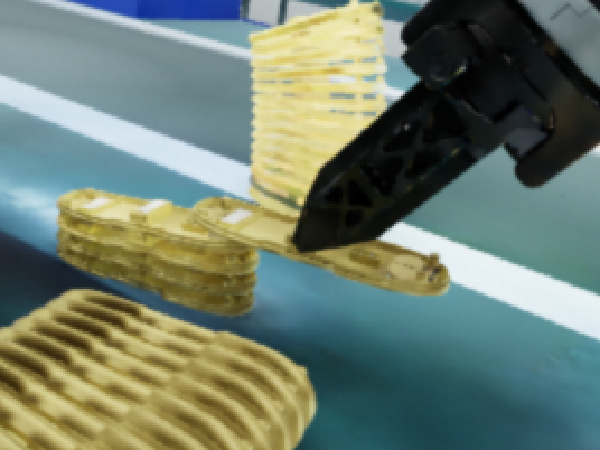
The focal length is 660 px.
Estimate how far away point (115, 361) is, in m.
0.20
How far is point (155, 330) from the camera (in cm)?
21.1
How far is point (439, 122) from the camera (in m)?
0.19
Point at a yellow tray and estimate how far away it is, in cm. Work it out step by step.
Pixel: (251, 220)
Endpoints: (190, 212), (449, 282)
Span in pixels = √((449 − 190)² + (282 − 212)²) = 268 px
Real span ≈ 9.7 cm
Depth = focal length × real span / span in pixels = 660 × 9.7 / 268 = 23.9 cm
